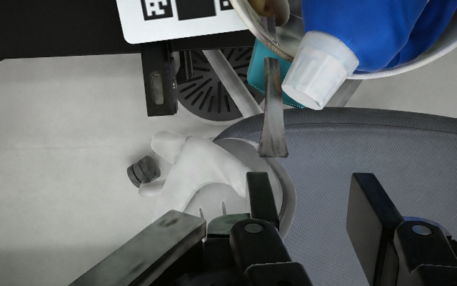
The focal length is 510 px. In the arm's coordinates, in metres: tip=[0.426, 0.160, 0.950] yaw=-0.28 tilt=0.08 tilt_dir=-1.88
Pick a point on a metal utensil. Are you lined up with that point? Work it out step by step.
Metal utensil: at (273, 107)
Where the gripper would land: above the picture
Offset right in the picture: about -0.009 m
Offset up in the picture: about 0.014 m (measured in the arm's xy plane; from this camera angle, the point appears below the landing spot)
Picture right, in the arm's axes = (cos(yaw), sin(yaw)) = (cos(-0.28), sin(-0.28)) = (0.961, -0.276)
Picture up, in the arm's axes = (-sin(yaw), cos(yaw)) = (0.276, 0.961)
Move = offset right * picture right + offset up * picture up = -0.009 * (0.961, -0.276) + 0.014 * (0.276, 0.961) = (-0.005, 0.016) m
Target = tip + move = (0.426, 0.160) + (-0.005, 0.016) = (0.421, 0.176) m
Length of the move = sqrt((-0.005)^2 + 0.016^2) = 0.017 m
Lined up (within 0.02 m)? 0.017 < 0.02, so yes
